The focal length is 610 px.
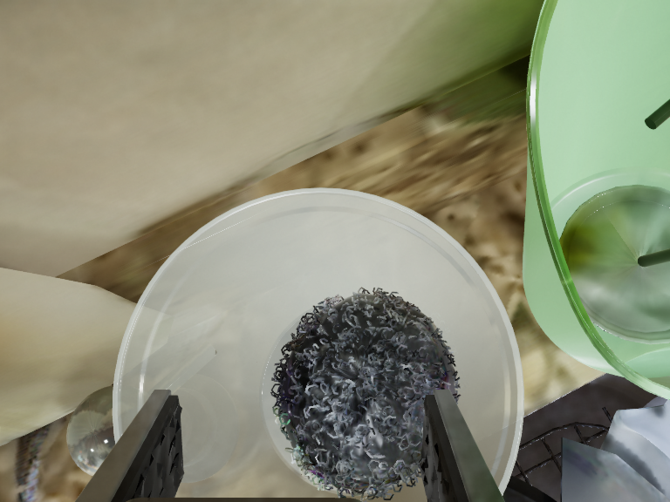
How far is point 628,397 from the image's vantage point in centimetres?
45.8

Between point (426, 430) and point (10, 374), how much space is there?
0.520 feet

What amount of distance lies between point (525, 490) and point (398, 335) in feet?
0.42

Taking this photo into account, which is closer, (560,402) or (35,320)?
(35,320)

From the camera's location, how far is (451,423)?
132 mm

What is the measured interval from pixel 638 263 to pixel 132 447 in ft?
0.75

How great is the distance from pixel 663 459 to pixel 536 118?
25.9 cm

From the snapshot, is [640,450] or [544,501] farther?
[640,450]

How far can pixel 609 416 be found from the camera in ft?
1.47

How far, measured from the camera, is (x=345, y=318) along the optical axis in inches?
9.78

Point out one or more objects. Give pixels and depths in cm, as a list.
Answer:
- steel wool scourer (356,427): 23.1 cm
- wire dish rack (601,432): 44.8 cm

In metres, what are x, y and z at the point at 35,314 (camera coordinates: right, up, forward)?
(-0.094, -0.020, 0.191)

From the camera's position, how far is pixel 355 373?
23.6cm

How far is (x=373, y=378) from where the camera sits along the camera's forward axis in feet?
0.77

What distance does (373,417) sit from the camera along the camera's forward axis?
0.748 ft

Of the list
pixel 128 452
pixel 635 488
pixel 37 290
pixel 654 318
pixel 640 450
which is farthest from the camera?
pixel 640 450

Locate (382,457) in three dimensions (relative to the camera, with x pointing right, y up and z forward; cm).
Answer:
(1.7, -7.6, 22.5)

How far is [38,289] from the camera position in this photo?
180mm
